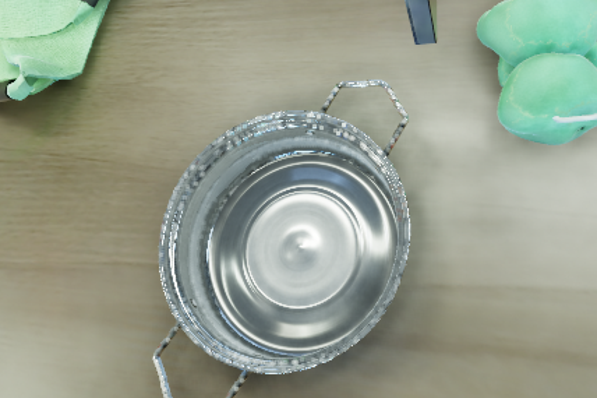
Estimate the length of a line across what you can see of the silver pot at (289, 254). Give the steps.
Real size ≈ 9.9 cm
Opposite edges: (159, 247), (408, 247)
Size in the image = 408 - 159 = 249 px
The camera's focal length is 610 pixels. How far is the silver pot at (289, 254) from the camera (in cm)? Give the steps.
Distance = focal length · real size / size in the image = 610 · 9.9 / 249 = 24.3 cm
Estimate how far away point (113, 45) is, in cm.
33.4
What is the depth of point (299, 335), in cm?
24.0
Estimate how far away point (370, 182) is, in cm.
25.7
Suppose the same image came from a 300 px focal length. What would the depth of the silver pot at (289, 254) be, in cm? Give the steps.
Distance = focal length · real size / size in the image = 300 · 9.9 / 249 = 11.9 cm
